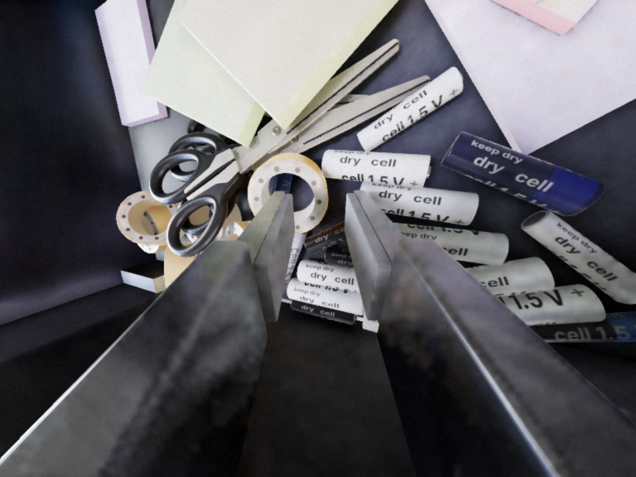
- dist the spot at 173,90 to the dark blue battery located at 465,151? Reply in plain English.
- It comes to 15.0 cm.
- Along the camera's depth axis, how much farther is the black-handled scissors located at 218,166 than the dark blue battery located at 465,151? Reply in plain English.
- Something like 3.4 cm.
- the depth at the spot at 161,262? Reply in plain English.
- I'd say 20.1 cm.
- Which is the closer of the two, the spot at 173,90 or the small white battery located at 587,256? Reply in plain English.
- The small white battery located at 587,256 is in front.
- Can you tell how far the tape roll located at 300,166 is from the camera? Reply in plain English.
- The depth is 9.5 cm.
